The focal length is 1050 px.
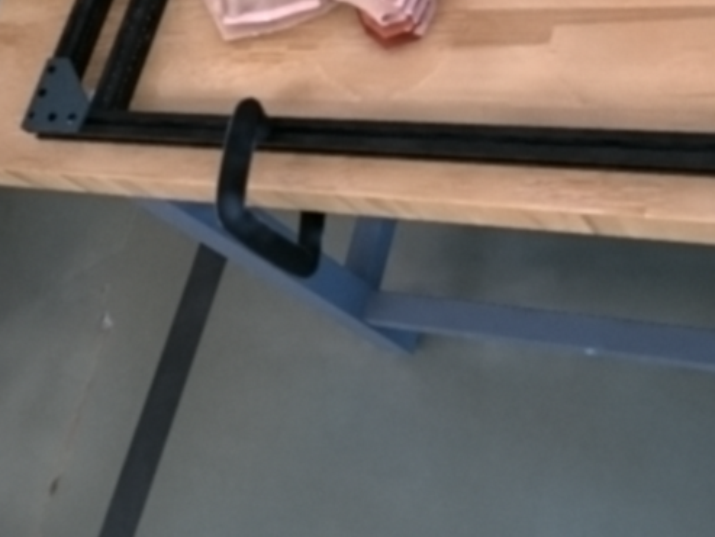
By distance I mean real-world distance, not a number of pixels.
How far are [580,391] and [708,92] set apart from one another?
82.1cm

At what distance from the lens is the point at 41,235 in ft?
6.30

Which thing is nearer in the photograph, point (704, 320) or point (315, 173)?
point (315, 173)

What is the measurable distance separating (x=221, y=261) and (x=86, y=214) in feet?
1.05

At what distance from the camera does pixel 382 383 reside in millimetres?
1506

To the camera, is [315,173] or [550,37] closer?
[550,37]

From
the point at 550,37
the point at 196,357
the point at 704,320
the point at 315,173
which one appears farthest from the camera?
the point at 196,357

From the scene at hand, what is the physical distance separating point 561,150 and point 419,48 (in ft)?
0.49

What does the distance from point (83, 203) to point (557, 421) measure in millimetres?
963

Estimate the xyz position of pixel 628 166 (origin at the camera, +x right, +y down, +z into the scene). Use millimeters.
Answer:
(158, -59, 596)

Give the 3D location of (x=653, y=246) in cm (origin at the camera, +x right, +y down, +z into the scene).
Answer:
(39.7, -2.9, 138.2)

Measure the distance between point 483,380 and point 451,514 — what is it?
0.18m

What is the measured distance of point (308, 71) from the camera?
0.74m

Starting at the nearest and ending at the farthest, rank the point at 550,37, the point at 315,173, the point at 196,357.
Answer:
the point at 550,37
the point at 315,173
the point at 196,357

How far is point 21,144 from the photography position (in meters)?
0.85

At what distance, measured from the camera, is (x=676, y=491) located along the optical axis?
1.27m

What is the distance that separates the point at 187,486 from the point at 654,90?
1156mm

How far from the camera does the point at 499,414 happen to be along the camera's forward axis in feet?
4.62

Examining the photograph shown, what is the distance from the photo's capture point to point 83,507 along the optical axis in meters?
1.68

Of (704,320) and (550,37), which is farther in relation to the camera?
(704,320)

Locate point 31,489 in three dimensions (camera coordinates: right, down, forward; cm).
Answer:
(-50.3, 34.0, 173.3)

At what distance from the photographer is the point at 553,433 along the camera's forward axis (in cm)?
136.6

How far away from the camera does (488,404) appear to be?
142.1 centimetres
